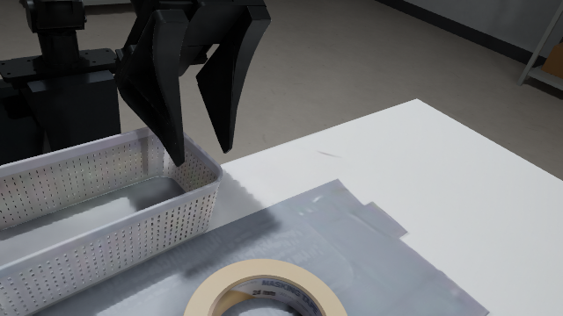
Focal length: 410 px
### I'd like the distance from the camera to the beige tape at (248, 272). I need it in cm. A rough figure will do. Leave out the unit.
29

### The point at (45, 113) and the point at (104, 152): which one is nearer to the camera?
point at (104, 152)

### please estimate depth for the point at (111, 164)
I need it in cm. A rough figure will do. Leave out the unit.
35

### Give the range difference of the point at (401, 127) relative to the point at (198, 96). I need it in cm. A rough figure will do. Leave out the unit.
-149

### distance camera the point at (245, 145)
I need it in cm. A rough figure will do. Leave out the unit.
177

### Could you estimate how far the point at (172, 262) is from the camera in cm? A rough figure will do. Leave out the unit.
32

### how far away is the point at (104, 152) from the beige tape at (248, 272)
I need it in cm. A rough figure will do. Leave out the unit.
16

